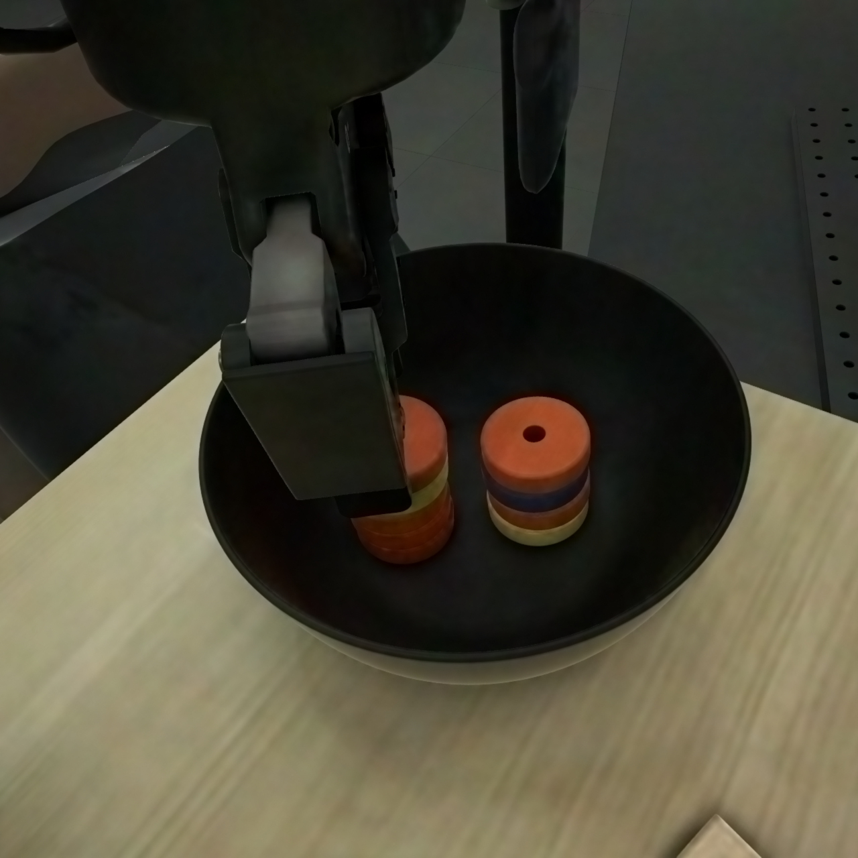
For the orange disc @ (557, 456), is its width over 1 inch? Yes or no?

Yes

